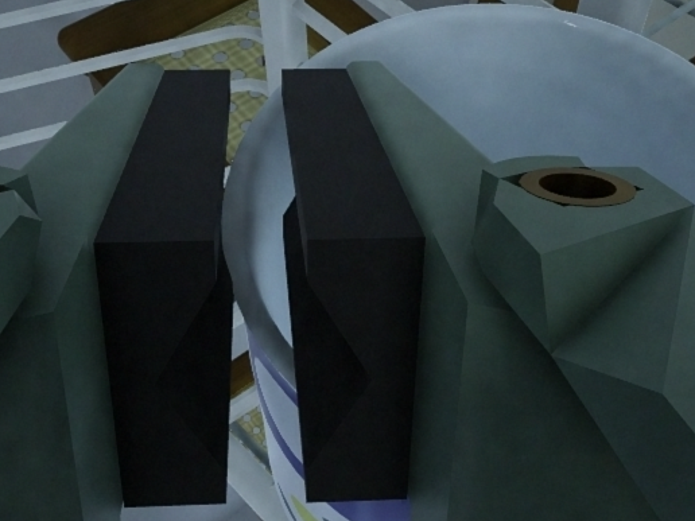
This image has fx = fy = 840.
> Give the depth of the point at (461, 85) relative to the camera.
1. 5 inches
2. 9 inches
1.
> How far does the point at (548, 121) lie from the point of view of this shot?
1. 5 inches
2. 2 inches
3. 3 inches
1.
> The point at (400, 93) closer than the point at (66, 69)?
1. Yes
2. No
1.
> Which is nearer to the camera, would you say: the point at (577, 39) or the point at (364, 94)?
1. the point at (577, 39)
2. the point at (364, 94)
2.
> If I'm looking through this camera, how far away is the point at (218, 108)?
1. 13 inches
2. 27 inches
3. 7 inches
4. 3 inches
4.
